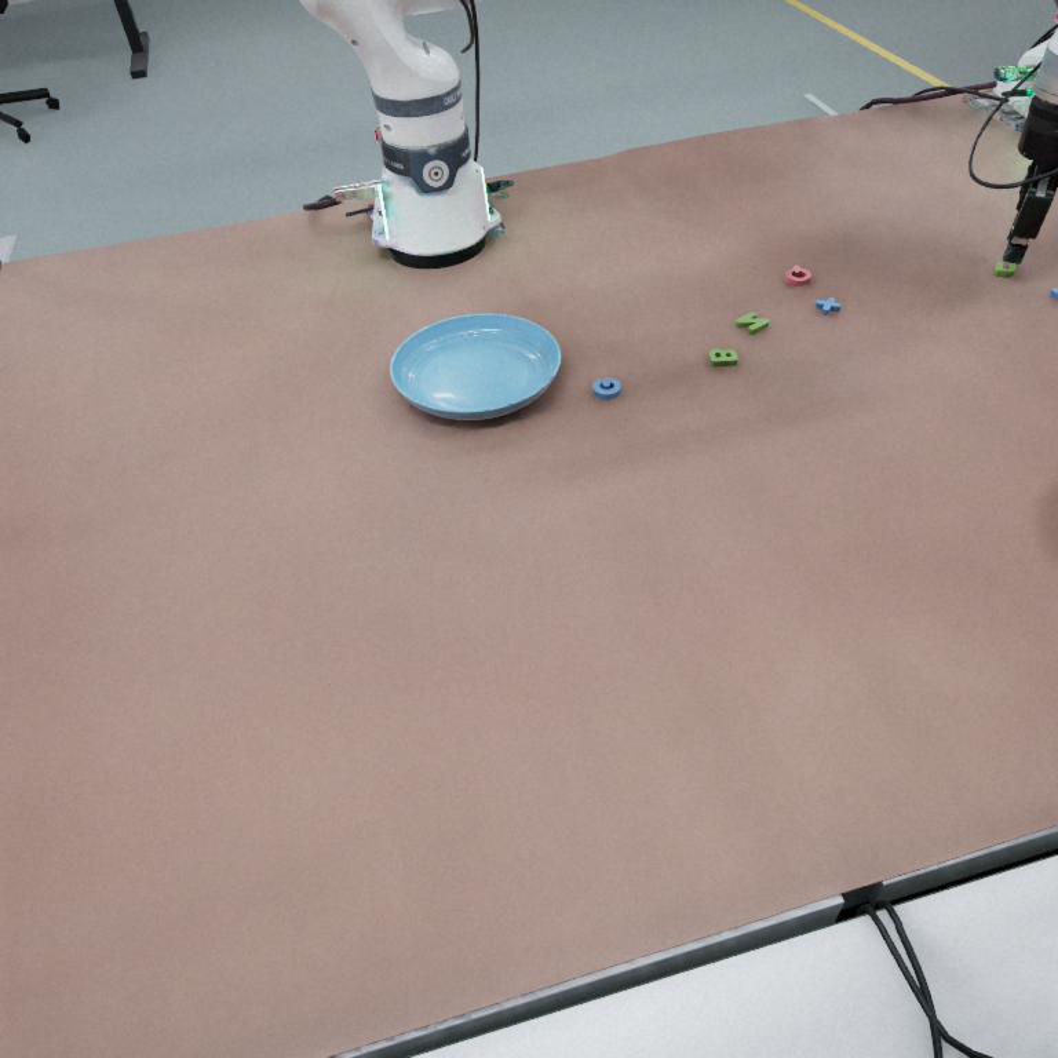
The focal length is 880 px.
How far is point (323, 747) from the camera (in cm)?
69.8
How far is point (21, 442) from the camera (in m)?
1.005
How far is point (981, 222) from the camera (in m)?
1.214
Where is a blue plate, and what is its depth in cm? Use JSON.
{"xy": [524, 356], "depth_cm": 105.4}
